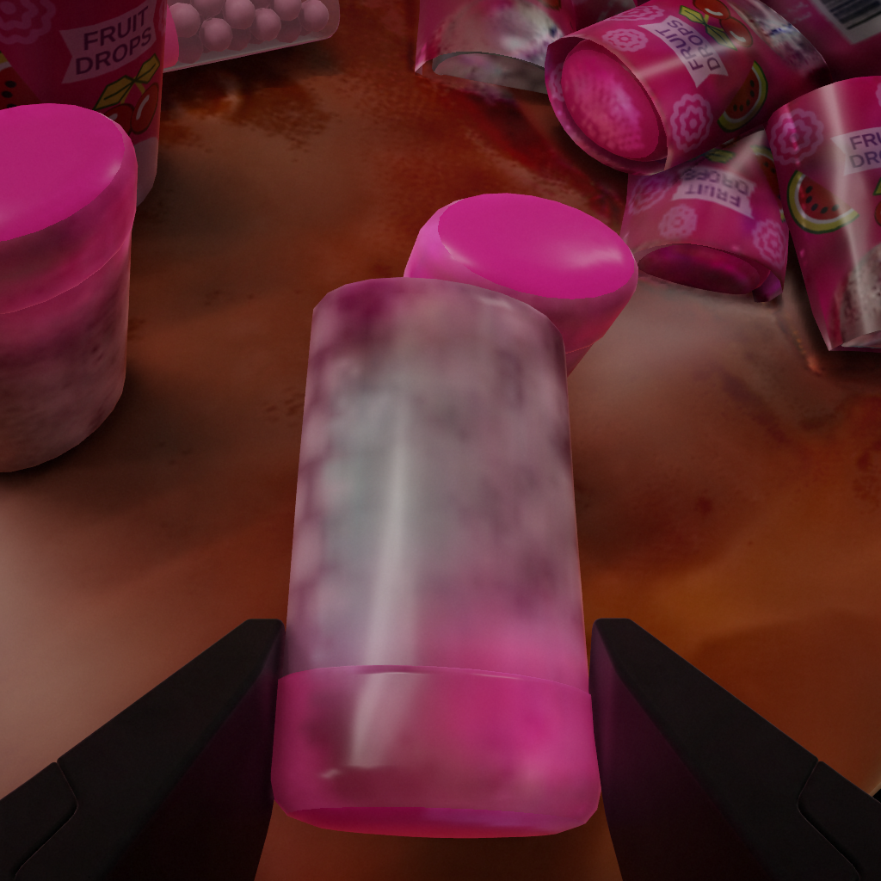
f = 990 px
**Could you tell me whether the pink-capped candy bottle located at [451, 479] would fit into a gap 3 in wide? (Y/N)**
Y

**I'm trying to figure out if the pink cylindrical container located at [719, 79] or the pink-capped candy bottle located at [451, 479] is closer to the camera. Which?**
The pink-capped candy bottle

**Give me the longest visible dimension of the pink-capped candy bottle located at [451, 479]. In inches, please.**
2.6 in

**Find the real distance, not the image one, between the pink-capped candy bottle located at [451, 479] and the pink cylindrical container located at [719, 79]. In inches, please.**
6.9 in

